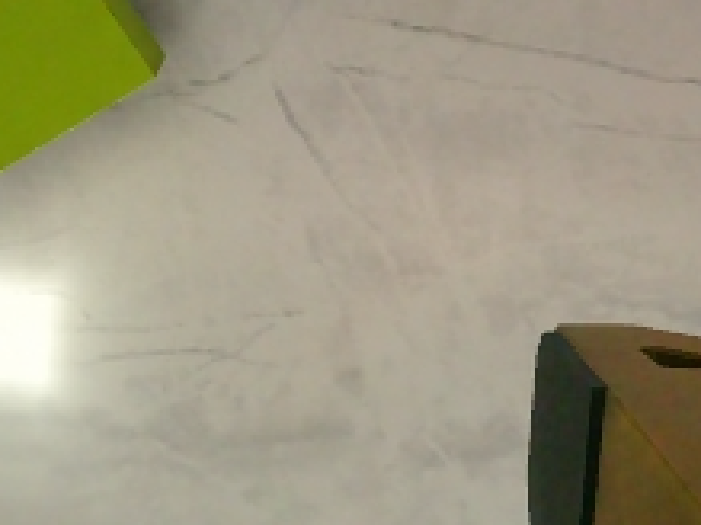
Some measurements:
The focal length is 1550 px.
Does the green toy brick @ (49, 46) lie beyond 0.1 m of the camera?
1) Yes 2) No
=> 1) Yes
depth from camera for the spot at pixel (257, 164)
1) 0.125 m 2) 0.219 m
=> 2) 0.219 m
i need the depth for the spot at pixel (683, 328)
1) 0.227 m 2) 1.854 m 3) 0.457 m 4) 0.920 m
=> 1) 0.227 m
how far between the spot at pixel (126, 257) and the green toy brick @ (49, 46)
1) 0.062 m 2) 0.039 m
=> 2) 0.039 m
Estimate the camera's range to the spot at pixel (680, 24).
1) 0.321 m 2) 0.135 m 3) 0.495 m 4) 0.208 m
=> 4) 0.208 m
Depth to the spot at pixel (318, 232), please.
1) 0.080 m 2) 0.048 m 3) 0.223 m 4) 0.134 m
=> 3) 0.223 m
